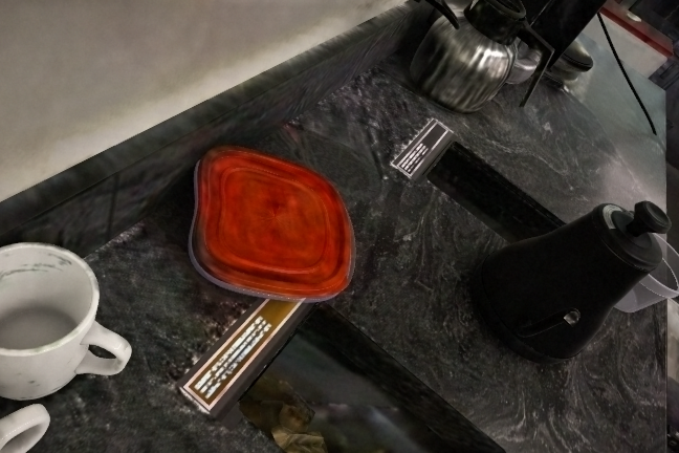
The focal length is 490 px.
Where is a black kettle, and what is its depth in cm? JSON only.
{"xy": [545, 321], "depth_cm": 46.1}
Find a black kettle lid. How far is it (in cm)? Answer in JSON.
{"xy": [616, 229], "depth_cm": 48.7}
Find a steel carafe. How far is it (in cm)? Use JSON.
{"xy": [452, 68], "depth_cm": 81.0}
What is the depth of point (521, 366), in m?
0.557
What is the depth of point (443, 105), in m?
0.859
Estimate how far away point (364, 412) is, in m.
0.618
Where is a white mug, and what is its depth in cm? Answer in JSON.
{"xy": [25, 301], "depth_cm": 37.0}
